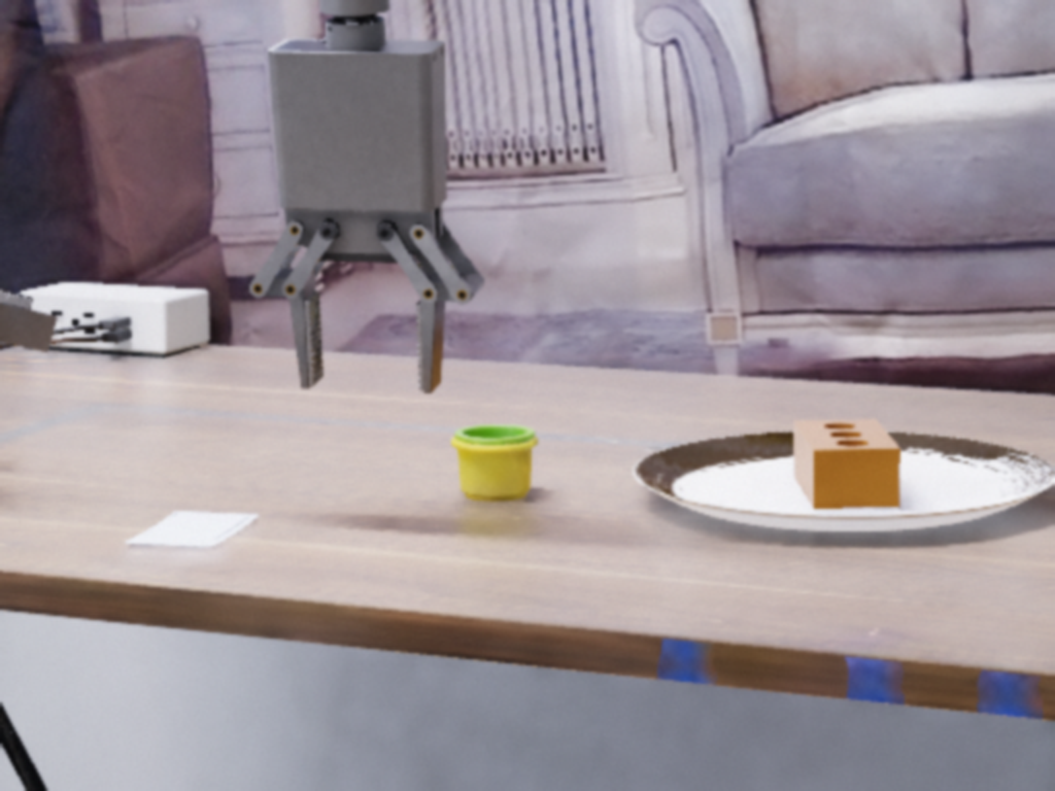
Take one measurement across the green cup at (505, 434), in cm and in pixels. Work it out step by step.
True size ≈ 5.0 cm
Edge pixels: (455, 434), (535, 434)
Size in the image = 535 - 455 = 80 px
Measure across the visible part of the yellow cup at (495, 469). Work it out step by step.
True size ≈ 4.4 cm
Edge pixels: (460, 469), (531, 469)
Size in the image = 531 - 460 = 71 px
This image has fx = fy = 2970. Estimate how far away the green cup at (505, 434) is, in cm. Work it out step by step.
Distance = focal length × true size / size in the image = 2970 × 5.0 / 80 = 185.6 cm
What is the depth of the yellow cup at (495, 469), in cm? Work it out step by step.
Distance = focal length × true size / size in the image = 2970 × 4.4 / 71 = 184.1 cm
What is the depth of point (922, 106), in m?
2.18
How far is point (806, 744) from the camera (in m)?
3.04
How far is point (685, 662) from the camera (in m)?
1.53
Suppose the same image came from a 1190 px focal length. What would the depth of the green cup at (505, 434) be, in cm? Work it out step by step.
Distance = focal length × true size / size in the image = 1190 × 5.0 / 80 = 74.4 cm
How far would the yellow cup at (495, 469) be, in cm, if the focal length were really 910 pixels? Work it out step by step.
Distance = focal length × true size / size in the image = 910 × 4.4 / 71 = 56.4 cm
